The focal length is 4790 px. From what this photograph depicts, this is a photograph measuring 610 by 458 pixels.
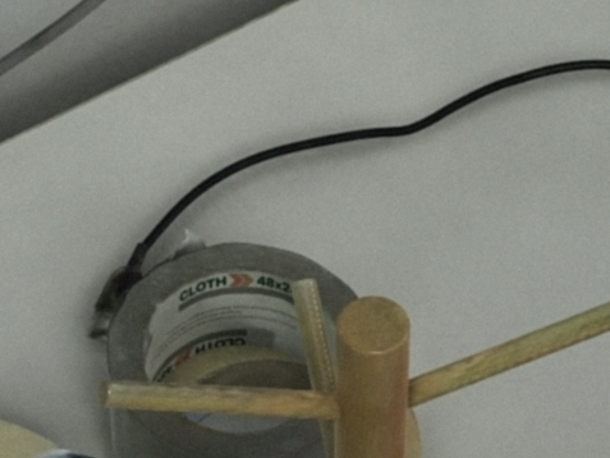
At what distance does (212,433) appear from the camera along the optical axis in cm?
179.2

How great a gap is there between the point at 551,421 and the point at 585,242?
91 millimetres

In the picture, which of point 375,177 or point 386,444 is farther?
point 375,177

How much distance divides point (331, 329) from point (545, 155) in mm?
177

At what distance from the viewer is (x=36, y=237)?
194.2 centimetres

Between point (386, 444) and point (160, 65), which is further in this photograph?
point (160, 65)

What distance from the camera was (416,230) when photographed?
1944 millimetres

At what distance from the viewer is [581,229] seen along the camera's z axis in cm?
194.4

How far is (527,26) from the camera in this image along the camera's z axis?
79.18 inches

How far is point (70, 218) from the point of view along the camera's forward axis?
1948 mm

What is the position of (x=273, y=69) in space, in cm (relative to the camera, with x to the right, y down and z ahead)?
(-1.3, -6.6, 199.7)

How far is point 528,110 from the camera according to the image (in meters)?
1.983

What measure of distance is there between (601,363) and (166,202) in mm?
192

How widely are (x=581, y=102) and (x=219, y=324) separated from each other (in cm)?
21.1

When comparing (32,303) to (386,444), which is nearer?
(386,444)

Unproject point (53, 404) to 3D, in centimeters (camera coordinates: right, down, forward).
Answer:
(-9.9, 6.9, 189.0)

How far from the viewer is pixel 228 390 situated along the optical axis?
1490 mm
